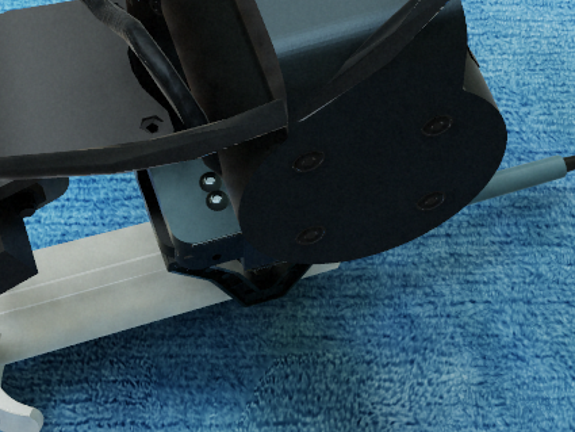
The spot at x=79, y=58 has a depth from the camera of 0.435 m.
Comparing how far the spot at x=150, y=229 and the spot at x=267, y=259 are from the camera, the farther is the spot at x=150, y=229.
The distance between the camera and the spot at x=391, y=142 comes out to 0.319 m.
